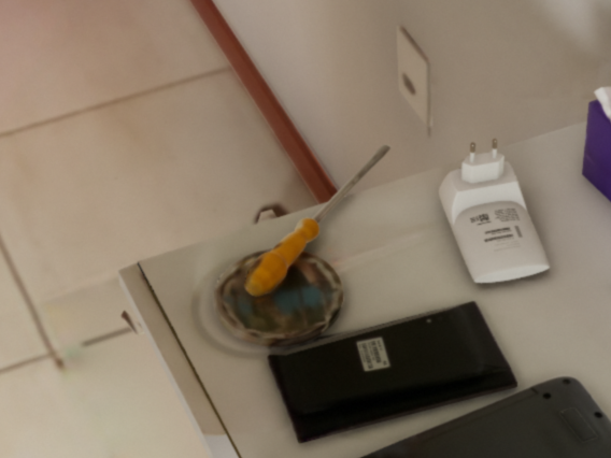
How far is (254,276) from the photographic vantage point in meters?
1.44

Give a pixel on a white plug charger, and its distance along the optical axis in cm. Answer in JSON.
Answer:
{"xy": [495, 212], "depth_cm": 149.9}

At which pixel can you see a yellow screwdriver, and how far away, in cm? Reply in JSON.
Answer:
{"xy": [266, 278], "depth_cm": 144.1}

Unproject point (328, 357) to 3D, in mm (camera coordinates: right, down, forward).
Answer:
(17, 96, 1401)

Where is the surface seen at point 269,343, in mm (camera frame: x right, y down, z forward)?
(-28, 88, 1432)

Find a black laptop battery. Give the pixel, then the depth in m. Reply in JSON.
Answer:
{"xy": [435, 363], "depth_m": 1.389}

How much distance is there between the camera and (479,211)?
150.1 centimetres

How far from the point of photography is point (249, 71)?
277.4cm

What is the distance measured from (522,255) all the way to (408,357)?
14.1 centimetres

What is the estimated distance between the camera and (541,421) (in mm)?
1340

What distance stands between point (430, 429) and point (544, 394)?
0.292 ft

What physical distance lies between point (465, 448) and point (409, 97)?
2.951 feet

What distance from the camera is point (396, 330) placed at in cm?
141.6

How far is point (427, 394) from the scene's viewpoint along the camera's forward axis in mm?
1387

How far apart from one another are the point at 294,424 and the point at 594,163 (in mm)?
356

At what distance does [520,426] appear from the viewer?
1.34m

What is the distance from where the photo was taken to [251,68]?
2.77 metres
